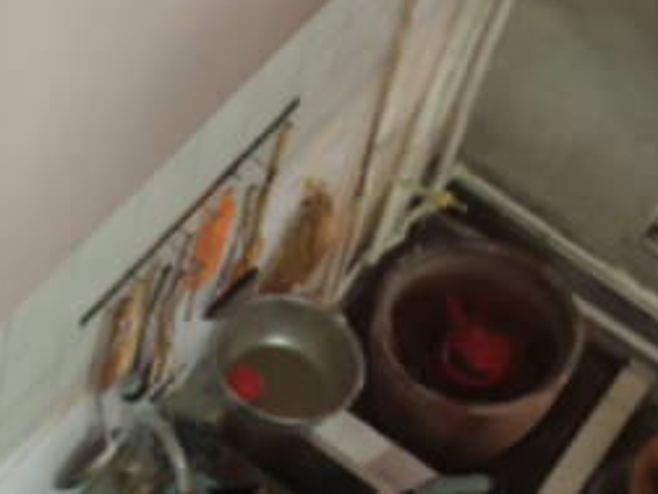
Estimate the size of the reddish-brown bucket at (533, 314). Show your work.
Real span ≈ 53.7 cm
Edge pixels: (477, 237), (477, 461)
Span in pixels = 461 - 237 = 224 px
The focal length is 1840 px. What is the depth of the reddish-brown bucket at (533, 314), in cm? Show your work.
Distance from the camera = focal length · real span / span in pixels = 1840 · 53.7 / 224 = 441.1 cm
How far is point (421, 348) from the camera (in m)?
4.402
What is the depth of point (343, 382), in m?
3.603
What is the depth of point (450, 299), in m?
4.496
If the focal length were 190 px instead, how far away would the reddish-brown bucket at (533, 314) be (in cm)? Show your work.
Distance from the camera = focal length · real span / span in pixels = 190 · 53.7 / 224 = 45.5 cm
